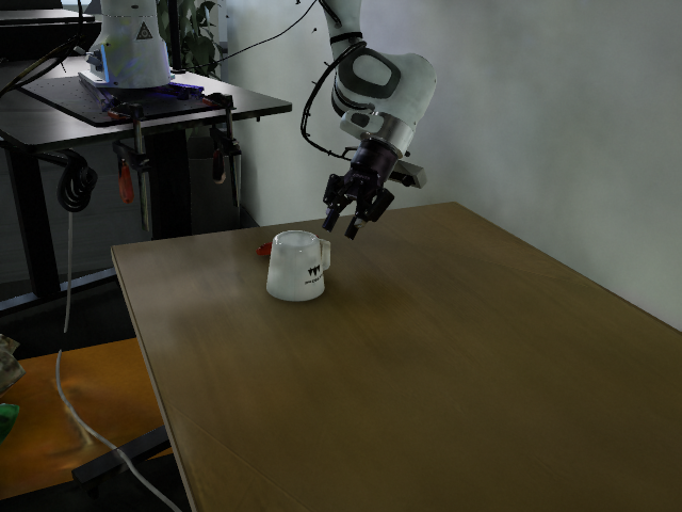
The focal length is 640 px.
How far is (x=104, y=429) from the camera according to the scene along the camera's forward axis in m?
1.799

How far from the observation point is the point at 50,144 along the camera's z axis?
1.125 m

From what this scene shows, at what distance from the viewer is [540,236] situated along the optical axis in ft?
4.061

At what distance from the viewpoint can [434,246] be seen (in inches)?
48.35

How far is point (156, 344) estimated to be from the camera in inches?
34.73

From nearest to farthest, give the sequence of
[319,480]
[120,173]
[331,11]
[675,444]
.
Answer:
[319,480] < [675,444] < [331,11] < [120,173]

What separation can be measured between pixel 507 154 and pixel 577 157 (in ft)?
0.612

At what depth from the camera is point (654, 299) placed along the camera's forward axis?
102.0cm

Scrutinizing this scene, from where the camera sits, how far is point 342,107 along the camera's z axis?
121.6 cm

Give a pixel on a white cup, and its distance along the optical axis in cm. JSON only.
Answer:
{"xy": [301, 251], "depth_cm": 98.2}

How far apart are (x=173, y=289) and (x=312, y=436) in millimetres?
414

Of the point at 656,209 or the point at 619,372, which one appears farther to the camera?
the point at 656,209

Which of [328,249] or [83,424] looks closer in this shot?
[328,249]

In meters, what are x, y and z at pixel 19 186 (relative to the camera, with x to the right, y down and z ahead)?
(-1.068, -0.232, 2.112)

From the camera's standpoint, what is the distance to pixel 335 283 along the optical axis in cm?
107.2

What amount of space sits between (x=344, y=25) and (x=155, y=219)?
1.968 feet

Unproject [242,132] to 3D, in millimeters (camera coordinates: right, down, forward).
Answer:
(-456, -570, 2941)

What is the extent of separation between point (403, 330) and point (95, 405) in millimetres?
1296
